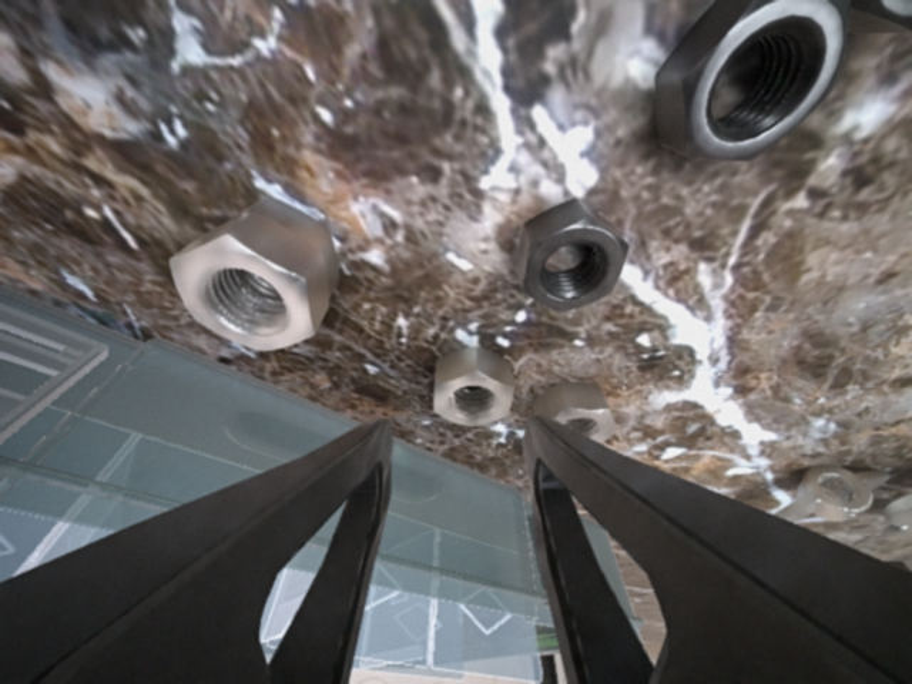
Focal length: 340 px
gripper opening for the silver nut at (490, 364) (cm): 2
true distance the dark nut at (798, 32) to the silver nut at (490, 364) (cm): 8
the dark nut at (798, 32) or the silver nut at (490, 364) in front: dark nut
